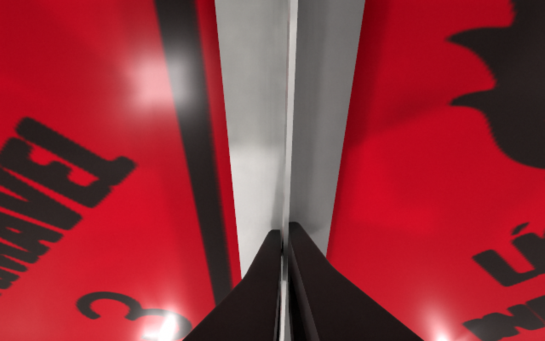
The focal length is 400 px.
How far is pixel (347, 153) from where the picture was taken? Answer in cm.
12.8 centimeters
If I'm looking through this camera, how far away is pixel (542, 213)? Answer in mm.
147 millimeters
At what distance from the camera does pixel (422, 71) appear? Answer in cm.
10.7 centimeters
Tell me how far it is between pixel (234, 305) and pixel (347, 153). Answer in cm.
6.9 centimeters
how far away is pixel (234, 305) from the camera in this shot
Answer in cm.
7.4 centimeters
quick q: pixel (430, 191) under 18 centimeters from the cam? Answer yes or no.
Yes
